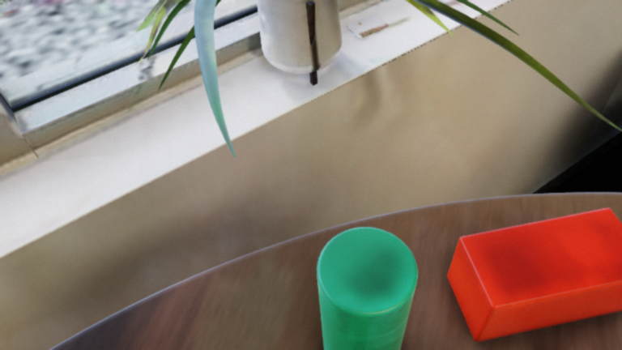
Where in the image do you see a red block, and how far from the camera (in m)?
(543,274), 0.159 m

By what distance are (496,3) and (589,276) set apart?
61.8 centimetres

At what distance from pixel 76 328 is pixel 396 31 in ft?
1.901

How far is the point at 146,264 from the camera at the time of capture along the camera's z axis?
0.596 metres

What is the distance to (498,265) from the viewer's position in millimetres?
162

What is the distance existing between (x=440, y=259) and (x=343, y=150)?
49.2cm

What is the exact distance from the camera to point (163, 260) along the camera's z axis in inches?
24.04

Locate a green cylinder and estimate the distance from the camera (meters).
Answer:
(372,288), 0.127 meters

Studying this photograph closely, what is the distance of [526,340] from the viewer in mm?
175

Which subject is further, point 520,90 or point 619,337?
point 520,90

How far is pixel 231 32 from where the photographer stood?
61.7cm

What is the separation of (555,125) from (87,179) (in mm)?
1041

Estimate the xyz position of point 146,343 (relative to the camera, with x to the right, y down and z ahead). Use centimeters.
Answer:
(-6.5, 6.6, 18.3)

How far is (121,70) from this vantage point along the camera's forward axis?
0.580 meters

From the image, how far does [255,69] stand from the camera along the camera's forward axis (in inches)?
24.41

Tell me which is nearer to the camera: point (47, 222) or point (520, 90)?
point (47, 222)

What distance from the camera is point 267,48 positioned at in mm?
556

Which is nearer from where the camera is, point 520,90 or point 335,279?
point 335,279

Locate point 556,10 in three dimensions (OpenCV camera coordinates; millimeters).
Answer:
(411, -274, 782)
